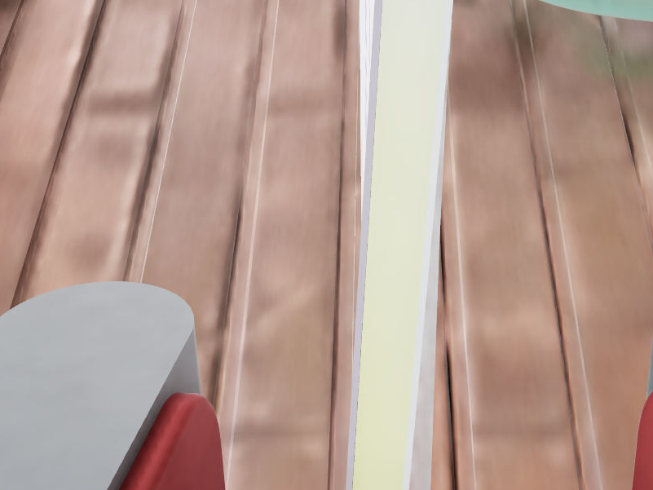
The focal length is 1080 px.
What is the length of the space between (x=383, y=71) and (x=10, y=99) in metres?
0.690

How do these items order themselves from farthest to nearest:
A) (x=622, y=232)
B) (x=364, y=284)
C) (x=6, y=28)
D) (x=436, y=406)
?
(x=6, y=28) > (x=622, y=232) > (x=436, y=406) > (x=364, y=284)

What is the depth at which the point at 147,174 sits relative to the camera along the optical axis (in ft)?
2.204

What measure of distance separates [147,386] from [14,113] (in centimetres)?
65.7

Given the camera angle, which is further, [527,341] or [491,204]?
[491,204]

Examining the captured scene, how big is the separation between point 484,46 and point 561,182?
0.141m

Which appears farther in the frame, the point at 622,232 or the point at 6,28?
the point at 6,28

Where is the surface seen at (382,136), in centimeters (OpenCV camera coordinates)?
(0.4, -0.7, 7.3)

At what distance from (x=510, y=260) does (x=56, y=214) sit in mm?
272

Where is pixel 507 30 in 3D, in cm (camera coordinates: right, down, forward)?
(12.6, -14.9, 74.9)

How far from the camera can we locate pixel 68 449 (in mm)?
83

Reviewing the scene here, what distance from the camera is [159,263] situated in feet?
2.019

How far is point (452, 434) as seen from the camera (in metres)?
0.533

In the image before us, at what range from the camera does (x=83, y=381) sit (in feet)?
0.299

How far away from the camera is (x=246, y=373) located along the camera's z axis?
1.841ft

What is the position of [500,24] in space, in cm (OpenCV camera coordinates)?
(12.2, -15.4, 75.3)

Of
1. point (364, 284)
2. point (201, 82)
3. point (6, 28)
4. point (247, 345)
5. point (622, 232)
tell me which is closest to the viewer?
point (364, 284)

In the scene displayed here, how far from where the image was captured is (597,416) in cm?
53.1

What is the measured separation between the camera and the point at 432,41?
0.229 ft

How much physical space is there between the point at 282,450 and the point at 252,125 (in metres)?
0.248

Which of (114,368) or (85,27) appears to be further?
(85,27)

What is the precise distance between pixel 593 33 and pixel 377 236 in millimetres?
703

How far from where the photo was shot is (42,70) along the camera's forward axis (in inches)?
29.24
